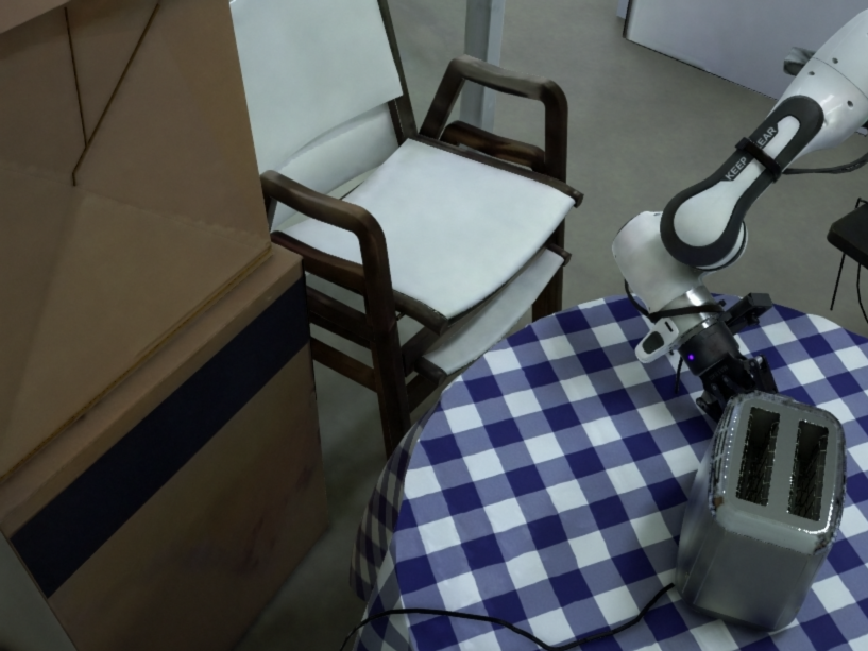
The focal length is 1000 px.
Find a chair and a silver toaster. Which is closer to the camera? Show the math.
Chair: pixel (449, 208), depth ≈ 196.0 cm
Silver toaster: pixel (793, 458), depth ≈ 114.6 cm
Compare the depths: 114.6 < 196.0
Answer: silver toaster
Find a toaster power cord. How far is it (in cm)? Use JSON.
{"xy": [555, 650], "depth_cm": 113.9}
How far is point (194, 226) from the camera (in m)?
1.361
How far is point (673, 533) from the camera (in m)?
1.283
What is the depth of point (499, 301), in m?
2.004
